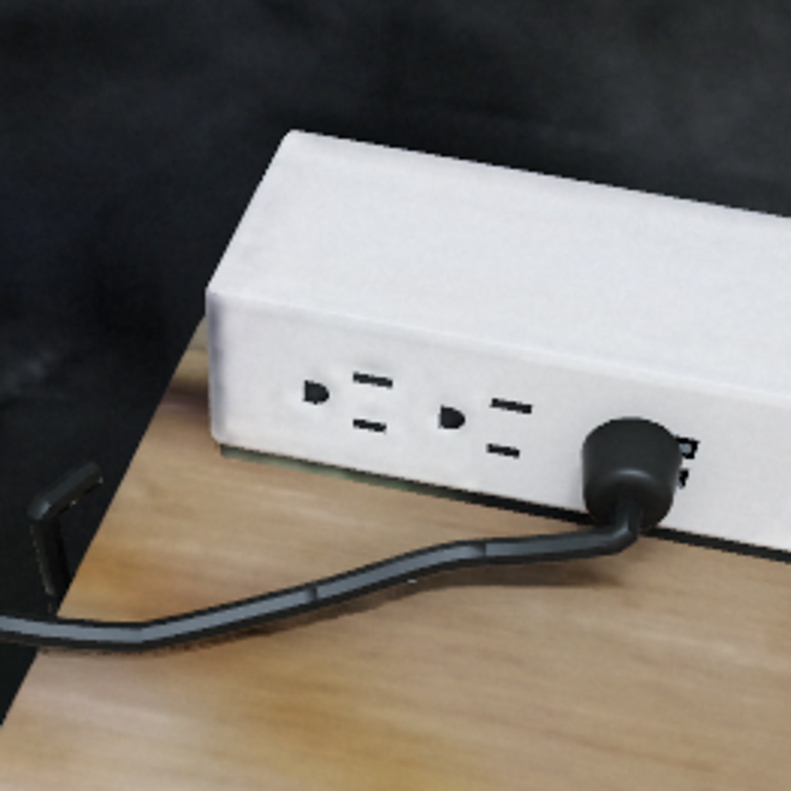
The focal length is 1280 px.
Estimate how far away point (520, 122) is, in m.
0.314
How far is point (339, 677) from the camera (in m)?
0.260
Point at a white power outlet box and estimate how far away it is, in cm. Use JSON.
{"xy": [554, 309], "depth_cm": 26.8}
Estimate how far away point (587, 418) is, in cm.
26.8
